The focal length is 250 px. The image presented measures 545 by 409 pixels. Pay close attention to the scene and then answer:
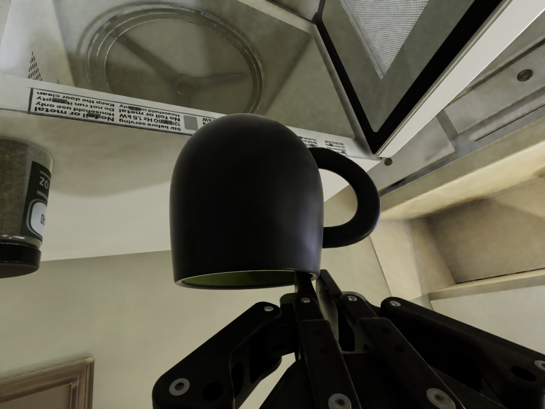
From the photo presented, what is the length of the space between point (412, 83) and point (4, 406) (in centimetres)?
72.4

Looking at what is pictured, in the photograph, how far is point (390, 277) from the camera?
1.02m

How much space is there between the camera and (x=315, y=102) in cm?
41.0

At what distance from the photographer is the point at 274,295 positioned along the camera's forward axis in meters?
0.72

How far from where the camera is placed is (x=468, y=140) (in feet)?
2.77

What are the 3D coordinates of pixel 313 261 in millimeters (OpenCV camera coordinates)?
(22, 31, 136)

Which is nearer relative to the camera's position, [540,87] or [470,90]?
[540,87]

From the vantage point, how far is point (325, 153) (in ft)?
0.59

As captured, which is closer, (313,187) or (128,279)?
(313,187)

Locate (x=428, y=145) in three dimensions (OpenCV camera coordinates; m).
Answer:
(0.590, -0.221, 0.935)

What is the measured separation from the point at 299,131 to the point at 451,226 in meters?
1.38

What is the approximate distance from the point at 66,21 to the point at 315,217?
0.43 m

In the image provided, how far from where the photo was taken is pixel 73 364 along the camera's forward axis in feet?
1.44

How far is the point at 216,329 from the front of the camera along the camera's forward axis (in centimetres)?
60.2

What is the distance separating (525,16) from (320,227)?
20.8cm

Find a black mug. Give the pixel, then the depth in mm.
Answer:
(257, 176), 128 mm

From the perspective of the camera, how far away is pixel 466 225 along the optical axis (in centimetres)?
125.7

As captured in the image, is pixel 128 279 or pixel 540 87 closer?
pixel 128 279
